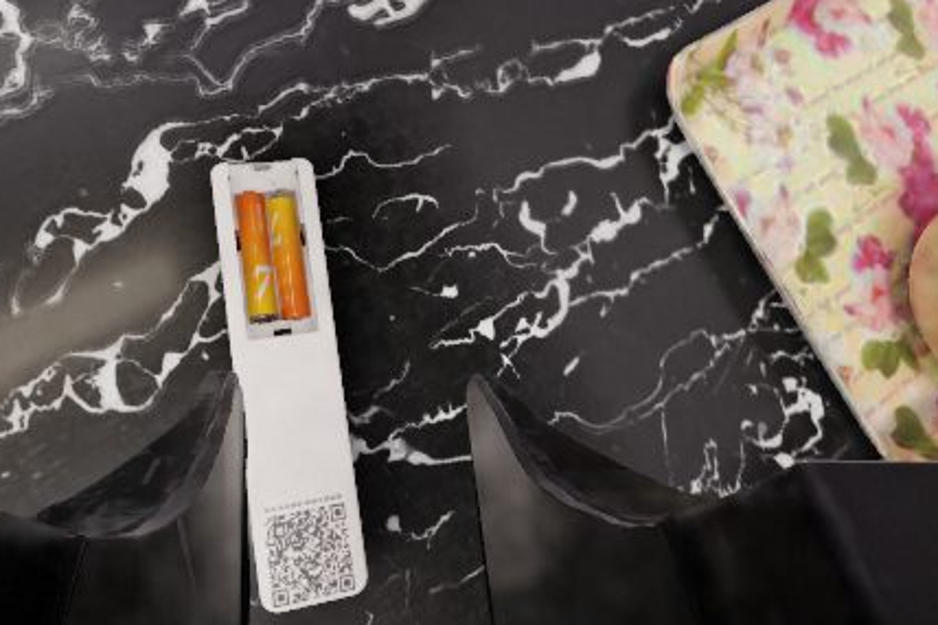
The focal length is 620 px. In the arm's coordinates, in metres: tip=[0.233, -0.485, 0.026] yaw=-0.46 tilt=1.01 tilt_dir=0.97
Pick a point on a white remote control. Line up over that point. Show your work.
White remote control: pixel (296, 441)
Where the gripper would land: (320, 375)
Gap right in the image: about -0.008 m
Gap up in the image: about -0.022 m
Image right, in the arm's axes = (cos(yaw), sin(yaw)) = (cos(-0.46), sin(-0.46)) = (0.896, -0.444)
Image up, in the arm's axes = (-sin(yaw), cos(yaw)) = (0.444, 0.896)
Move = gap right * image right + gap up * image up = -0.008 * (0.896, -0.444) + (-0.022) * (0.444, 0.896) = (-0.017, -0.016) m
New position = tip + move = (0.233, -0.485) + (-0.017, -0.016) = (0.216, -0.501) m
Distance to move = sqrt((-0.017)^2 + (-0.016)^2) = 0.023 m
Already lined up (within 0.02 m)? 0.023 >= 0.02, so no
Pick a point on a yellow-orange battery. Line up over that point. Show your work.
Yellow-orange battery: pixel (288, 279)
Where the gripper would land: (320, 375)
Gap right in the image: about -0.011 m
Gap up in the image: about 0.033 m
Image right, in the arm's axes = (cos(yaw), sin(yaw)) = (cos(-0.46), sin(-0.46)) = (0.896, -0.444)
Image up, in the arm's axes = (-sin(yaw), cos(yaw)) = (0.444, 0.896)
Move = gap right * image right + gap up * image up = -0.011 * (0.896, -0.444) + 0.033 * (0.444, 0.896) = (0.005, 0.034) m
New position = tip + move = (0.233, -0.485) + (0.005, 0.034) = (0.238, -0.451) m
Distance to move = sqrt(0.005^2 + 0.034^2) = 0.034 m
Already lined up (within 0.02 m)? 0.034 >= 0.02, so no
